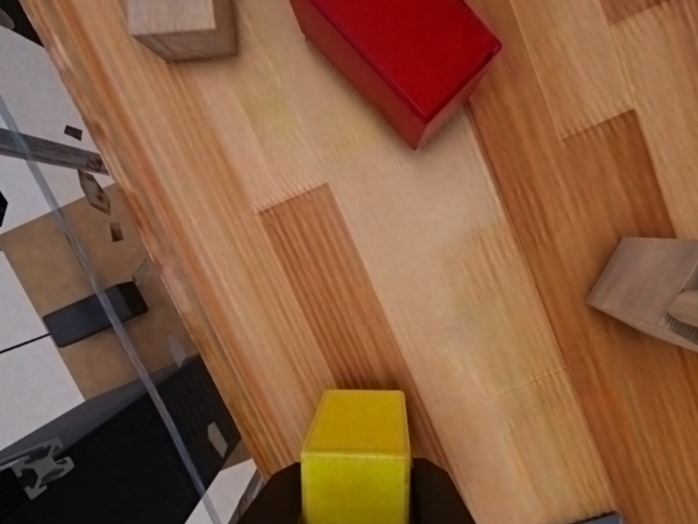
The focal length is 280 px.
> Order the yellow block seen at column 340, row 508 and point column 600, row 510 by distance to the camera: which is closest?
the yellow block seen at column 340, row 508
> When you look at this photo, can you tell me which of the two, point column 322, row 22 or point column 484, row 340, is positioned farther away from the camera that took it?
point column 484, row 340
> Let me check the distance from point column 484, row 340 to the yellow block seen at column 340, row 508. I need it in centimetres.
7 cm
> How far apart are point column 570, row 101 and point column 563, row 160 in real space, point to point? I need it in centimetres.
2 cm
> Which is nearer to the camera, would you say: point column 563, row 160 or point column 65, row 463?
point column 563, row 160
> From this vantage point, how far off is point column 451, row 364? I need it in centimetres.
11 cm
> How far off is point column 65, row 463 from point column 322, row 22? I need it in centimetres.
25 cm
